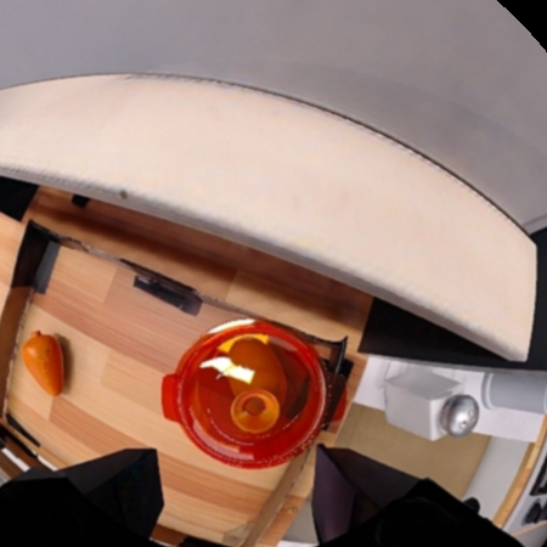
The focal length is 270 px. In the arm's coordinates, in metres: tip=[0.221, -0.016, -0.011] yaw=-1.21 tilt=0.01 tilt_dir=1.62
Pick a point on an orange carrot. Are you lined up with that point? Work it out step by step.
Orange carrot: pixel (49, 354)
Spot straight below the gripper: (240, 423)
Offset right in the image ≈ -0.138 m
Offset up in the image ≈ 0.024 m
Image right, in the arm's axes = (cos(yaw), sin(yaw)) = (cos(-1.21), sin(-1.21)) = (0.353, -0.936)
Image up, in the arm's axes = (-sin(yaw), cos(yaw)) = (0.936, 0.353)
Move = offset right × image right + offset up × image up = -0.138 × (0.353, -0.936) + 0.024 × (0.936, 0.353) = (-0.026, 0.138) m
Target = tip + move = (0.221, -0.016) + (-0.026, 0.138) = (0.195, 0.122) m
Distance to move = √((-0.026)² + 0.138²) = 0.140 m
Lined up (within 0.02 m)? 0.140 ≥ 0.02, so no
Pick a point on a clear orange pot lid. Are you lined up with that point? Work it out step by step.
Clear orange pot lid: pixel (276, 392)
Spot straight below the gripper: (240, 423)
Offset right in the image ≈ 0.017 m
Offset up in the image ≈ 0.016 m
Image right, in the arm's axes = (cos(yaw), sin(yaw)) = (cos(-1.21), sin(-1.21)) = (0.353, -0.936)
Image up, in the arm's axes = (-sin(yaw), cos(yaw)) = (0.936, 0.353)
Move = offset right × image right + offset up × image up = 0.017 × (0.353, -0.936) + 0.016 × (0.936, 0.353) = (0.021, -0.010) m
Target = tip + move = (0.221, -0.016) + (0.021, -0.010) = (0.242, -0.026) m
Distance to move = √(0.021² + (-0.010)²) = 0.023 m
Lined up (within 0.02 m)? 0.023 ≥ 0.02, so no
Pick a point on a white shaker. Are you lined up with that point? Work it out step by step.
White shaker: pixel (434, 398)
Spot straight below the gripper: (240, 423)
Offset right in the image ≈ 0.111 m
Offset up in the image ≈ 0.004 m
Image right, in the arm's axes = (cos(yaw), sin(yaw)) = (cos(-1.21), sin(-1.21)) = (0.353, -0.936)
Image up, in the arm's axes = (-sin(yaw), cos(yaw)) = (0.936, 0.353)
Move = offset right × image right + offset up × image up = 0.111 × (0.353, -0.936) + 0.004 × (0.936, 0.353) = (0.043, -0.102) m
Target = tip + move = (0.221, -0.016) + (0.043, -0.102) = (0.264, -0.118) m
Distance to move = √(0.043² + (-0.102)²) = 0.111 m
Lined up (within 0.02 m)? 0.111 ≥ 0.02, so no
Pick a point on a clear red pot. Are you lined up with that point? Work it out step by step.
Clear red pot: pixel (337, 406)
Spot straight below the gripper: (240, 423)
Offset right in the image ≈ 0.054 m
Offset up in the image ≈ 0.002 m
Image right, in the arm's axes = (cos(yaw), sin(yaw)) = (cos(-1.21), sin(-1.21)) = (0.353, -0.936)
Image up, in the arm's axes = (-sin(yaw), cos(yaw)) = (0.936, 0.353)
Move = offset right × image right + offset up × image up = 0.054 × (0.353, -0.936) + 0.002 × (0.936, 0.353) = (0.021, -0.050) m
Target = tip + move = (0.221, -0.016) + (0.021, -0.050) = (0.242, -0.066) m
Distance to move = √(0.021² + (-0.050)²) = 0.054 m
Lined up (within 0.02 m)? 0.054 ≥ 0.02, so no
